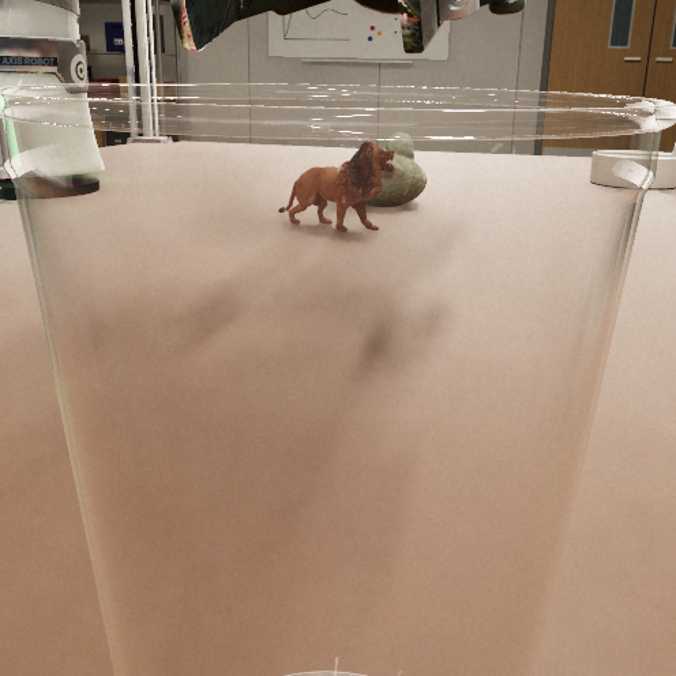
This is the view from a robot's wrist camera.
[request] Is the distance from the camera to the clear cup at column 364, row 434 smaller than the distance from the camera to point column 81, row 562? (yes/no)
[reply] yes
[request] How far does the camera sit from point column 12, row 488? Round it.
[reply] It's 30 centimeters away.
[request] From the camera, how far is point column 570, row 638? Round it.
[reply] Somewhere near 22 centimeters.
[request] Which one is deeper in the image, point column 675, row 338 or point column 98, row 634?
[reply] Farther: point column 675, row 338
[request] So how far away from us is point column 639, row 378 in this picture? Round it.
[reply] The depth is 41 centimeters.
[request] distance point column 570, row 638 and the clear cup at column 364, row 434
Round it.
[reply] About 15 centimeters apart.
